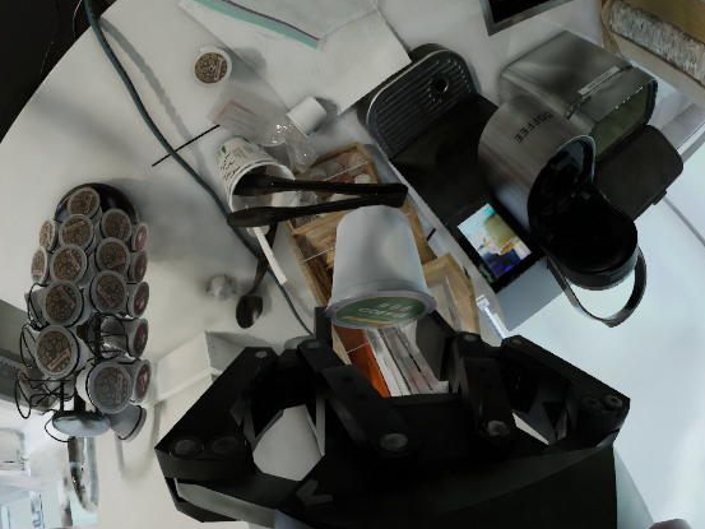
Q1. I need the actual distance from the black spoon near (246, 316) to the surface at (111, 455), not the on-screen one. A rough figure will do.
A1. Approximately 63 cm

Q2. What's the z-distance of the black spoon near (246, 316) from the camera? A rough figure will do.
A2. Approximately 75 cm

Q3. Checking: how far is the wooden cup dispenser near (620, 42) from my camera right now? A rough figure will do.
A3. Approximately 50 cm

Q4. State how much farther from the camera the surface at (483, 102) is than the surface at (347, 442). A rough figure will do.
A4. Approximately 42 cm

